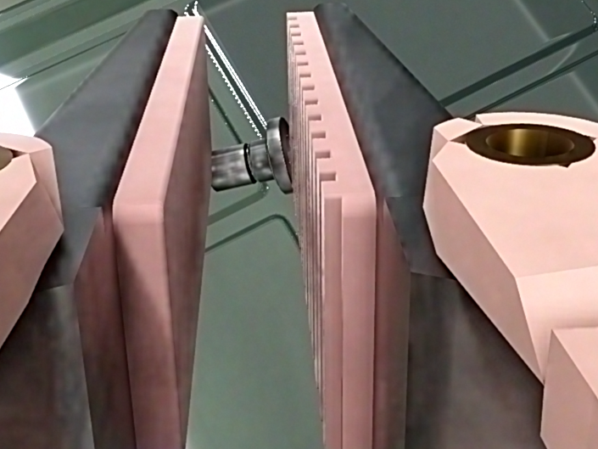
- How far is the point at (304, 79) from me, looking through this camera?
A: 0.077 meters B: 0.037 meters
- A
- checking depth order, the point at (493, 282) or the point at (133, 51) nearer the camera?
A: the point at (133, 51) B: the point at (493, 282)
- B
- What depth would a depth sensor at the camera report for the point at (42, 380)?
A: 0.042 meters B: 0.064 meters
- A
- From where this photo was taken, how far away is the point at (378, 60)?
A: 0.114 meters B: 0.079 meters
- B
